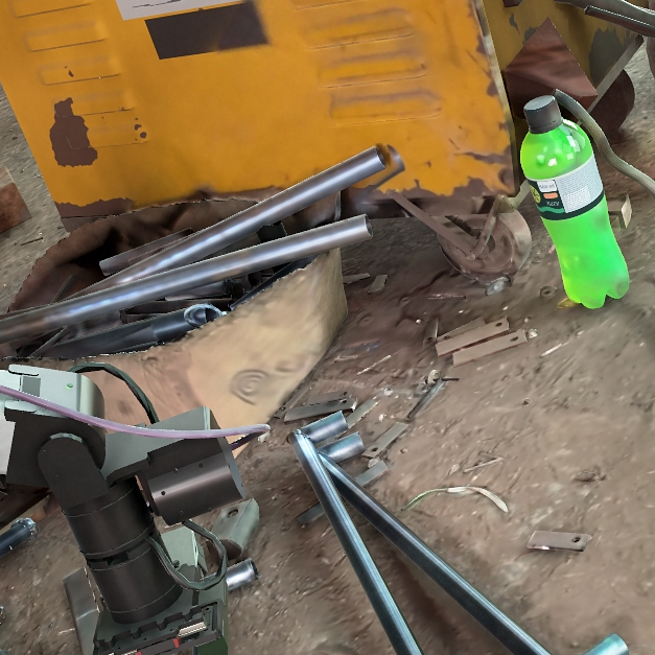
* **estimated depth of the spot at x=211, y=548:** 1.2 metres
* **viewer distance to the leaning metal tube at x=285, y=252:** 1.4 metres
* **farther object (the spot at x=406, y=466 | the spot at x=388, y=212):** the spot at x=388, y=212
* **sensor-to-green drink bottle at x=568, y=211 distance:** 1.3 metres
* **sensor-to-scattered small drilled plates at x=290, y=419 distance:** 1.4 metres
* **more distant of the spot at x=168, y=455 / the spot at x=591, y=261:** the spot at x=591, y=261
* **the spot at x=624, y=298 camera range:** 1.3 metres
